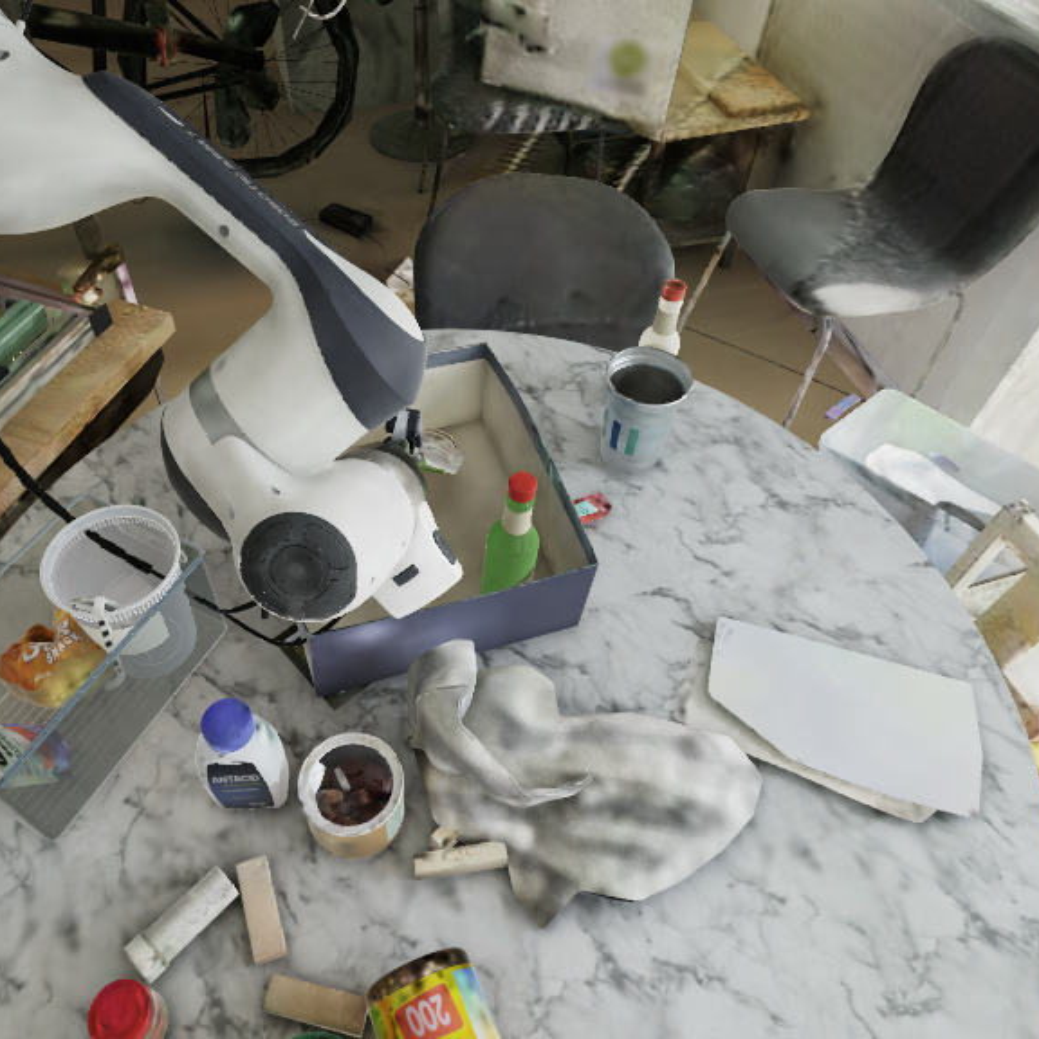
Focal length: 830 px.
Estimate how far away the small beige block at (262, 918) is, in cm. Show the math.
True span ~ 7.6 cm
Edges: (249, 860), (271, 959)
Span in the image = sqrt((271 - 249)**2 + (959 - 860)**2) = 101 px
Distance from the camera = focal length * true span / span in the image = 830 * 7.6 / 101 = 62.5 cm
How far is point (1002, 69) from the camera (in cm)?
156.0
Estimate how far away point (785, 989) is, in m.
0.628
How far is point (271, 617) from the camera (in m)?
0.842
